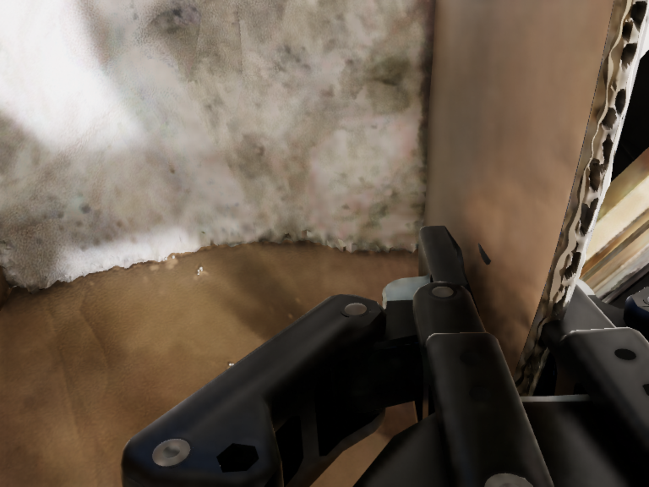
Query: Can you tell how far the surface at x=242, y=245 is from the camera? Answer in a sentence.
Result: I'd say 23.7cm.
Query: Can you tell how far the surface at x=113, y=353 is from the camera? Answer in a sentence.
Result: I'd say 19.7cm.
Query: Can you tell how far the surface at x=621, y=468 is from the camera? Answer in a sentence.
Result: I'd say 8.4cm.
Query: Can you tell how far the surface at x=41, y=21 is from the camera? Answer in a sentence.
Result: I'd say 22.9cm.
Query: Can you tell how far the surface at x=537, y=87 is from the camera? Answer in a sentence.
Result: I'd say 11.4cm.
